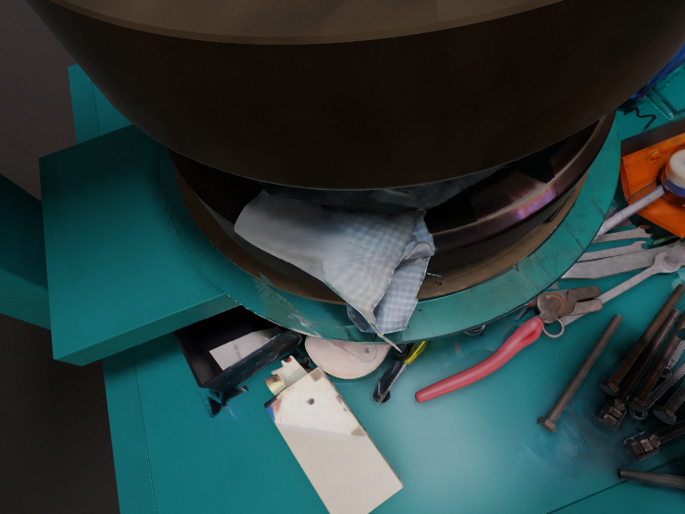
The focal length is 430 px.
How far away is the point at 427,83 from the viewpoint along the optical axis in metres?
0.144

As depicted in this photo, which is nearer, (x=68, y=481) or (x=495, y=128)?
(x=495, y=128)

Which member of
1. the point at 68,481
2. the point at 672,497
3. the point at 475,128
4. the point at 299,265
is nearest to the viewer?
the point at 475,128

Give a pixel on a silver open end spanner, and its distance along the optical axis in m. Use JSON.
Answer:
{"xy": [677, 248], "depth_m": 0.488}

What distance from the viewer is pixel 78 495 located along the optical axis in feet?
4.145

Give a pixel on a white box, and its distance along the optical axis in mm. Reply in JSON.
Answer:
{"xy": [352, 468], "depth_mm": 386}

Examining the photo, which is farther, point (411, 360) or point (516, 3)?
point (411, 360)

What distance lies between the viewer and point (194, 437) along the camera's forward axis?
1.544 ft

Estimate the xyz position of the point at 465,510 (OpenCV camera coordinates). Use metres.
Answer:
(0.119, 0.247, 0.415)

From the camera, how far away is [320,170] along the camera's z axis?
0.190m

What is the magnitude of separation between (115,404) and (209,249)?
239 mm

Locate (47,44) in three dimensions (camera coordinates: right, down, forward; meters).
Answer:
(-0.857, -0.618, 1.242)

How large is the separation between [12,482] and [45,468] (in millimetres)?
104

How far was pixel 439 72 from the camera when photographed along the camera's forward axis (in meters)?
0.140

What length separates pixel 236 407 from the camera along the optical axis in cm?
47.9

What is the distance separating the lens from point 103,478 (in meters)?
1.275

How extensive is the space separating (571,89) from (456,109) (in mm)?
49

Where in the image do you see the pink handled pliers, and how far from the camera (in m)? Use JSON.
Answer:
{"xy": [551, 302], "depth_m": 0.469}

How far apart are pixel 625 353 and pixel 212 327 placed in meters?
0.463

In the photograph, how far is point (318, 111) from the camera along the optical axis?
0.156 meters
